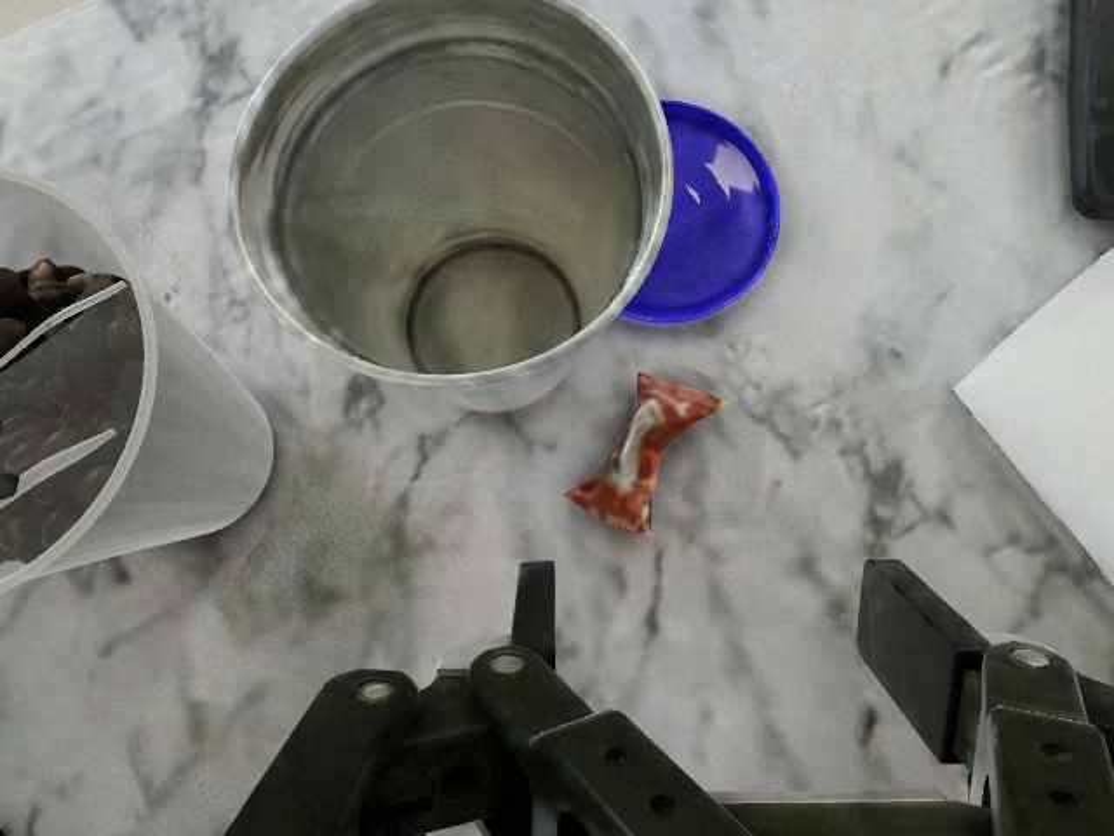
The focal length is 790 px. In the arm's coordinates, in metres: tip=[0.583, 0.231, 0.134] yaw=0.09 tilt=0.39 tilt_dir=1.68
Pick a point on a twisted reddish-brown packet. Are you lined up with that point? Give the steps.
Twisted reddish-brown packet: at (627, 485)
Where the gripper would land: (642, 573)
Offset right in the picture ~ -0.006 m
Offset up in the picture ~ 0.030 m
Picture right, in the arm's axes = (cos(yaw), sin(yaw)) = (cos(0.09), sin(0.09)) = (0.996, 0.090)
Picture up, in the arm's axes = (-sin(yaw), cos(yaw)) = (-0.090, 0.996)
Move = offset right * picture right + offset up * picture up = -0.006 * (0.996, 0.090) + 0.030 * (-0.090, 0.996) = (-0.009, 0.029) m
New position = tip + move = (0.583, 0.231) + (-0.009, 0.029) = (0.574, 0.260) m
Distance to move = sqrt((-0.009)**2 + 0.029**2) = 0.030 m
Lined up (within 0.02 m)? 0.030 >= 0.02, so no
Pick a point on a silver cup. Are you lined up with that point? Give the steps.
Silver cup: at (406, 235)
Where the gripper would land: (642, 573)
Offset right in the picture ~ -0.081 m
Offset up in the picture ~ 0.114 m
Picture right, in the arm's axes = (cos(yaw), sin(yaw)) = (cos(0.09), sin(0.09)) = (0.996, 0.090)
Picture up, in the arm's axes = (-sin(yaw), cos(yaw)) = (-0.090, 0.996)
Move = offset right * picture right + offset up * picture up = -0.081 * (0.996, 0.090) + 0.114 * (-0.090, 0.996) = (-0.091, 0.106) m
New position = tip + move = (0.583, 0.231) + (-0.091, 0.106) = (0.492, 0.337) m
Distance to move = sqrt((-0.091)**2 + 0.106**2) = 0.140 m
Lined up (within 0.02 m)? 0.140 >= 0.02, so no
